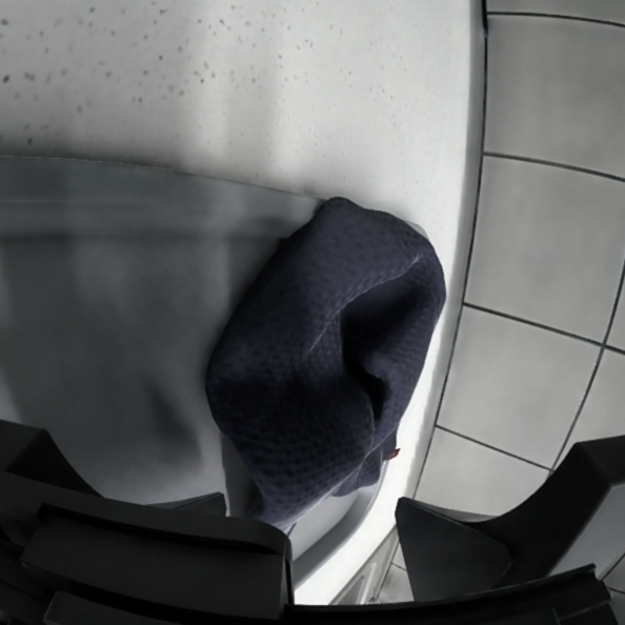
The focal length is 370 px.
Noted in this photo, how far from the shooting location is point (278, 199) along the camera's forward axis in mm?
138

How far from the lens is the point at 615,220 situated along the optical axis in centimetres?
32.3

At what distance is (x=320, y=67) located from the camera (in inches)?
6.35

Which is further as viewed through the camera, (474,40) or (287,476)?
(474,40)

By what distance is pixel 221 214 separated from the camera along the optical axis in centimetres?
12.2

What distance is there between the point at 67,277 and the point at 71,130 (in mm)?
45

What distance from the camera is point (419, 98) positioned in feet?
0.820

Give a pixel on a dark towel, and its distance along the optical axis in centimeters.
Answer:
(342,299), 15.5 centimeters

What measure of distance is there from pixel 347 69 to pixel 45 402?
211mm

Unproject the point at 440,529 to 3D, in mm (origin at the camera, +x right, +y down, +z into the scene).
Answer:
(37, 63, 91)

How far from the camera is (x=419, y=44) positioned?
9.10 inches

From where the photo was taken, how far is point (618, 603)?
0.356m

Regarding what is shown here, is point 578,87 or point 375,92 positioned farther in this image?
point 578,87

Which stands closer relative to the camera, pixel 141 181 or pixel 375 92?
pixel 141 181

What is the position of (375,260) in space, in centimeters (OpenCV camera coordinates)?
(2.6, -2.2, 15.5)

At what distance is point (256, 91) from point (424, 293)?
0.429 ft

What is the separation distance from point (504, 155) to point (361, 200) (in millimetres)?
295

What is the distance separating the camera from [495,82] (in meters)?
0.367
